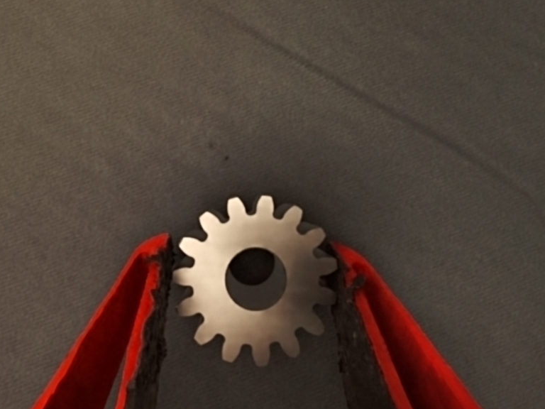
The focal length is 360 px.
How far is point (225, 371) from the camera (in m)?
0.119
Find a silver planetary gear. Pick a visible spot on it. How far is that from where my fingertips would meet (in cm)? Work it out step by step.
Where the fingertips would meet: pixel (253, 260), depth ≈ 10.5 cm
Silver planetary gear: pixel (228, 299), depth ≈ 8.9 cm
Forward = object depth - fingertip depth = 8.9 - 10.5 = -1.6 cm
Right of the fingertips ≈ -0.6 cm
Down from the fingertips ≈ 0.6 cm
Distance = √(forward² + right² + down²) = √((-1.6)² + (-0.6)² + 0.6²) = 1.8 cm
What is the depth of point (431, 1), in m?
0.135
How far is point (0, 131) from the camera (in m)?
0.126
